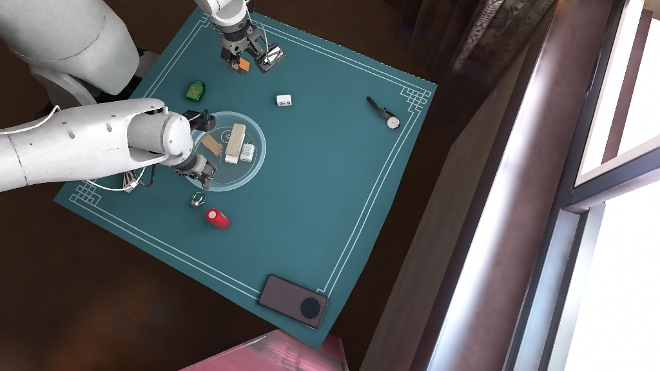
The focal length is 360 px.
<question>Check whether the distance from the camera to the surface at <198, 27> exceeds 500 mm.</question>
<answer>Yes.</answer>
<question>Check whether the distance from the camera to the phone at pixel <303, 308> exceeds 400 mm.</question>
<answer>Yes.</answer>
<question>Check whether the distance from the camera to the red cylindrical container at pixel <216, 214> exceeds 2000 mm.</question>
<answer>No.</answer>
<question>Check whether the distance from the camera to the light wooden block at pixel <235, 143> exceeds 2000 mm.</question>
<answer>No.</answer>
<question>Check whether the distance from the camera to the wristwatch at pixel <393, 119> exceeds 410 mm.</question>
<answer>Yes.</answer>
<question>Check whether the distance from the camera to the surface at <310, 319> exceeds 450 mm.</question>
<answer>Yes.</answer>
